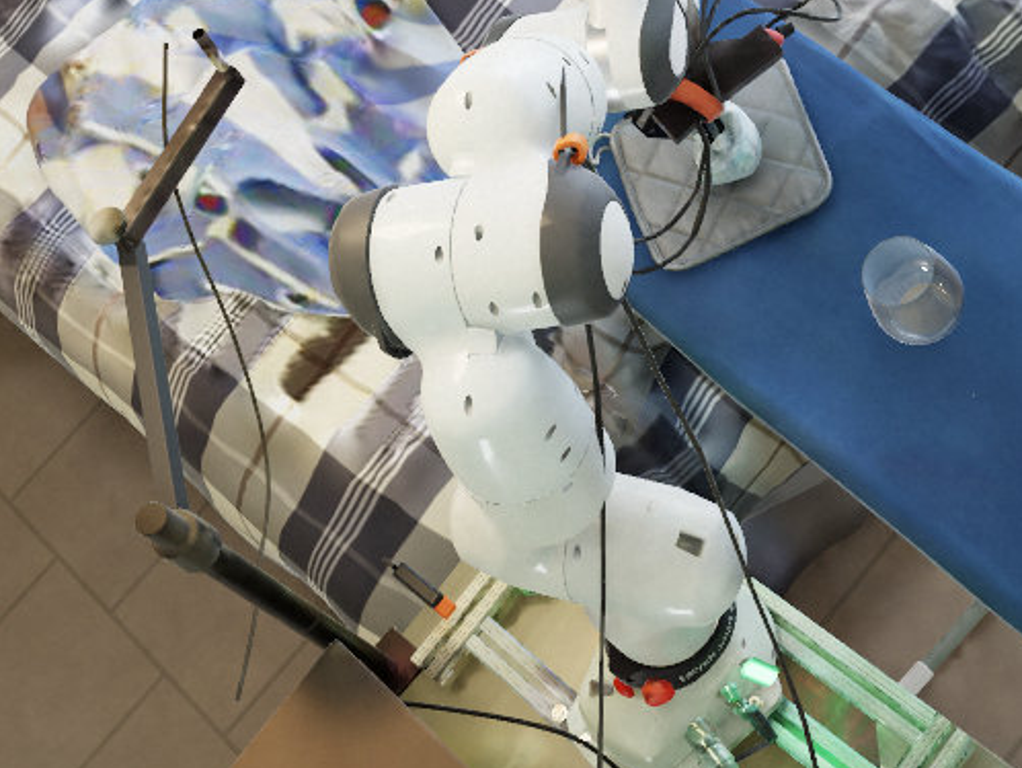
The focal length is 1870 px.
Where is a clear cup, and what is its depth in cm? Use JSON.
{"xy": [928, 309], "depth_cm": 175.3}
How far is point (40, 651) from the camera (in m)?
3.046
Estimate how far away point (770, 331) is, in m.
1.892
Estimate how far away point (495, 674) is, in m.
1.907
